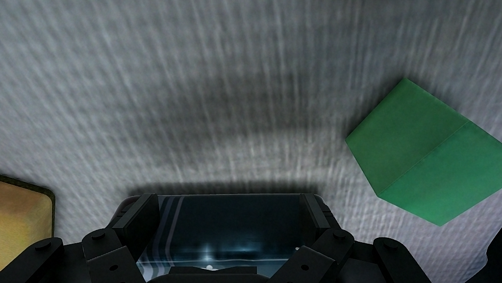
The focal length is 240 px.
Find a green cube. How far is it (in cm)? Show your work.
Pixel: (440, 175)
Endpoints: (394, 204), (459, 113)
Size in the image = √((459 − 394)² + (204 − 113)²) = 112 px
Real size ≈ 5.1 cm
Distance = focal length × real size ÷ size in the image = 240 × 5.1 ÷ 112 = 10.9 cm
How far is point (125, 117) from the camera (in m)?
0.154
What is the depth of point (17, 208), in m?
0.169
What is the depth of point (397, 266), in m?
0.086
